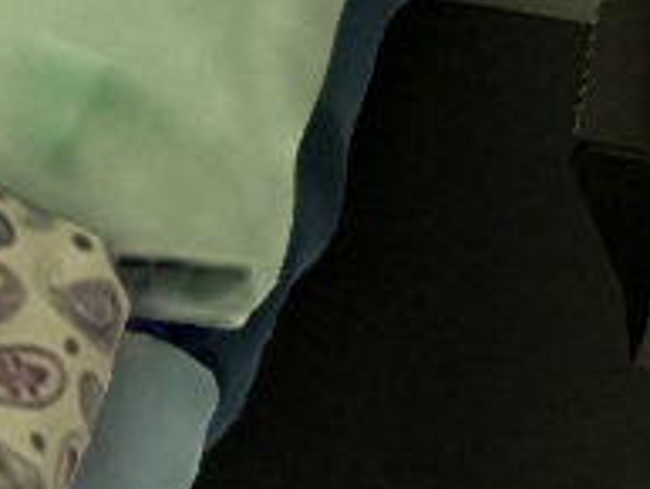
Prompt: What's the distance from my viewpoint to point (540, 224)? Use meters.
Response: 1.31

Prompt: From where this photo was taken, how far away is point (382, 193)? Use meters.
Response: 1.32

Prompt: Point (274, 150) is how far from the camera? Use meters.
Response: 1.22

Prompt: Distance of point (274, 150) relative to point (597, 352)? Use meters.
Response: 0.12

